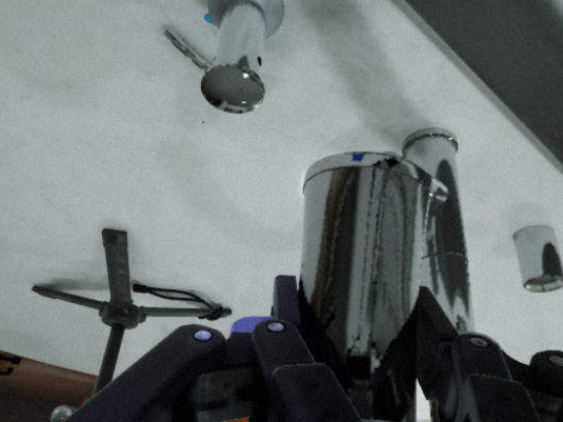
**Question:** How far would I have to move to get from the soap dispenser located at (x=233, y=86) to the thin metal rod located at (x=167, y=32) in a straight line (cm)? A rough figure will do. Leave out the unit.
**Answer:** 10

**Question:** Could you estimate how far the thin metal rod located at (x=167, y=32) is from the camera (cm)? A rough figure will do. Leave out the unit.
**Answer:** 34

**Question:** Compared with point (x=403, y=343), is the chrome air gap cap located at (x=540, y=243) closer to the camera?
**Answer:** No

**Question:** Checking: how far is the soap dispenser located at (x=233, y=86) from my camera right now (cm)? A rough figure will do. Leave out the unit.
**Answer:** 27

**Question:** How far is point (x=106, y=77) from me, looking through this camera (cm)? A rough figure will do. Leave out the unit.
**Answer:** 38

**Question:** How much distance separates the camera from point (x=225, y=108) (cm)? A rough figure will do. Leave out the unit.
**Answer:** 29

